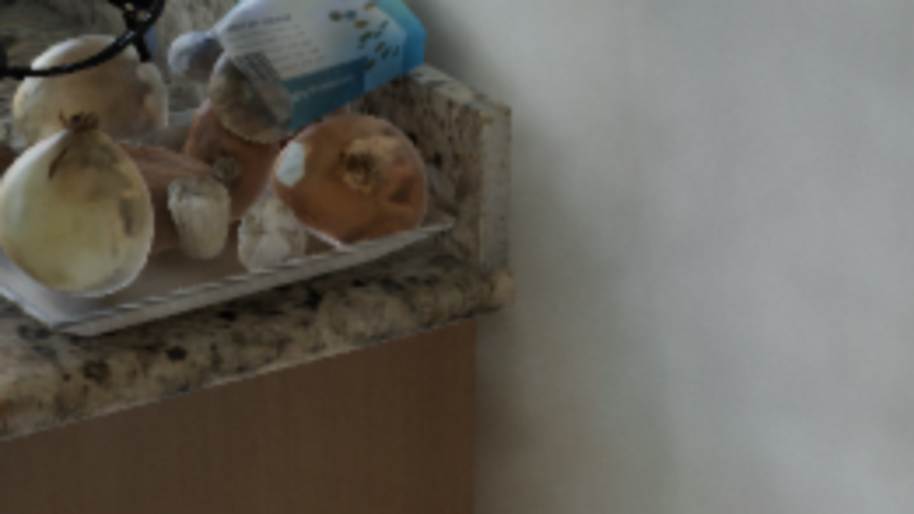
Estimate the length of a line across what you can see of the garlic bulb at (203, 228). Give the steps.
Real span ≈ 4.9 cm
Endpoints: (203, 175), (203, 258)
Span in the image = 258 − 175 = 83 px
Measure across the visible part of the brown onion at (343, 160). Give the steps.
Real span ≈ 7.7 cm
Endpoints: (332, 115), (364, 241)
Span in the image = √((364 − 332)² + (241 − 115)²) = 130 px
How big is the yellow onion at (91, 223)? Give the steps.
Real span ≈ 9.3 cm
Endpoints: (21, 153), (139, 272)
Span in the image = √((139 − 21)² + (272 − 153)²) = 168 px
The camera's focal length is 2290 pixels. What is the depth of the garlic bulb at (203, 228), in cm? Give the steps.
Distance from the camera = focal length × real span / span in the image = 2290 × 4.9 / 83 = 135.2 cm
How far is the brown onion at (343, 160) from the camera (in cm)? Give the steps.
Distance from the camera = focal length × real span / span in the image = 2290 × 7.7 / 130 = 135.6 cm
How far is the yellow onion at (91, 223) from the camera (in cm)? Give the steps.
Distance from the camera = focal length × real span / span in the image = 2290 × 9.3 / 168 = 126.8 cm
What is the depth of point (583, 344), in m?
1.346
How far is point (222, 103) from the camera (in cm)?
136.5
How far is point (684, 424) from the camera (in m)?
1.280
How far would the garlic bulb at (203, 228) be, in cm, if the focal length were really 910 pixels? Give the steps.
Distance from the camera = focal length × real span / span in the image = 910 × 4.9 / 83 = 53.7 cm
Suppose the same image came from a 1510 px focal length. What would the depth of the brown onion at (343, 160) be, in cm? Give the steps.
Distance from the camera = focal length × real span / span in the image = 1510 × 7.7 / 130 = 89.4 cm
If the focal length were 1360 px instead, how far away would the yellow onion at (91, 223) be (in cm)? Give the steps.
Distance from the camera = focal length × real span / span in the image = 1360 × 9.3 / 168 = 75.3 cm
